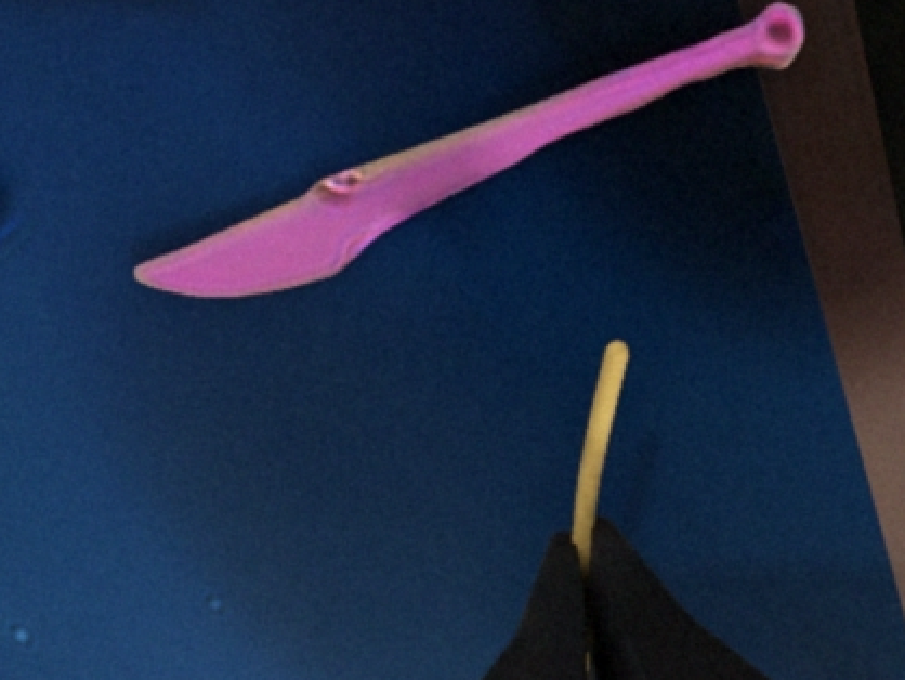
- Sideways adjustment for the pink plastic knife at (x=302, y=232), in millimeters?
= 43 left
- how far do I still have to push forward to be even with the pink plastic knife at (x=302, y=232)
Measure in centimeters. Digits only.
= 2.7
